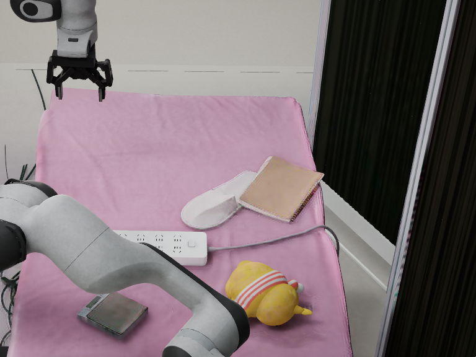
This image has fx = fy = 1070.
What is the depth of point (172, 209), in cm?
263.8
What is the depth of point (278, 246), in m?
2.548
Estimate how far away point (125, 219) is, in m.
2.598
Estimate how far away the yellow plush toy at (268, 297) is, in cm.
229.9
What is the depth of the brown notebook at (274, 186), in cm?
279.3
